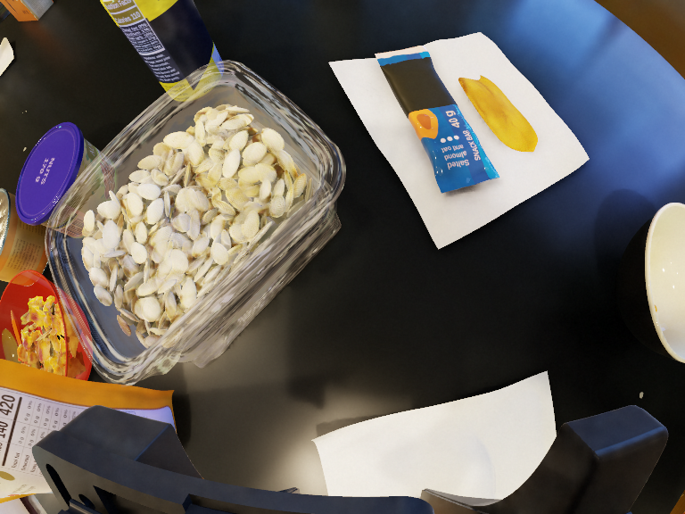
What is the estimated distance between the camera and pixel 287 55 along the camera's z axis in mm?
263

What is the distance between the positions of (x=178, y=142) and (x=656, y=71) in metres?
0.563

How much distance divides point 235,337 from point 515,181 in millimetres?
229

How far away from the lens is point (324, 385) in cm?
20.3

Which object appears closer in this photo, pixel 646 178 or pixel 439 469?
pixel 439 469

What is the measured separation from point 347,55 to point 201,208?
188mm

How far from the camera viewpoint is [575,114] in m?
0.238

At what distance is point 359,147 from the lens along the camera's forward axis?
0.237 meters

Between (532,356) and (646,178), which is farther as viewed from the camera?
(646,178)

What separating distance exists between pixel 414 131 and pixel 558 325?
179 millimetres

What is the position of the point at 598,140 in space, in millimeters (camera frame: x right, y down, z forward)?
(238, -108, 232)

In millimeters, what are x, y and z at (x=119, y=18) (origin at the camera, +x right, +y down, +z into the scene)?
(-147, -157, 143)

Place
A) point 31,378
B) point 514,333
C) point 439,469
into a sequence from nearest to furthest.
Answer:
point 31,378 → point 439,469 → point 514,333

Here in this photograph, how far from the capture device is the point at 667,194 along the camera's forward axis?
21.7cm

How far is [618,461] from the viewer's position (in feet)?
0.102

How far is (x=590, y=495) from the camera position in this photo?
0.032 metres

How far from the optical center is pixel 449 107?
224mm
